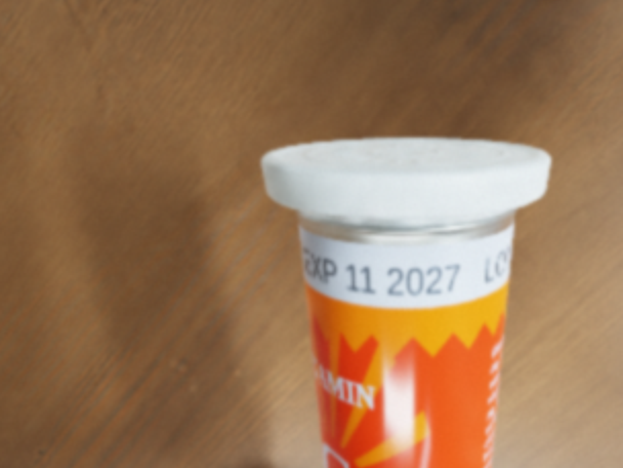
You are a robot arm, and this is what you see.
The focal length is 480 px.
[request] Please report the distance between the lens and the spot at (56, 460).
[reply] ~0.186 meters
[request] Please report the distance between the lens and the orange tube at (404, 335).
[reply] ~0.052 meters
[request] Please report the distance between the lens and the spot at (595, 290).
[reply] ~0.135 meters
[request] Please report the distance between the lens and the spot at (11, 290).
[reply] ~0.184 meters
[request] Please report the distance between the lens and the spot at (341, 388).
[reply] ~0.059 meters
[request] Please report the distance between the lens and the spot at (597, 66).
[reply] ~0.133 meters
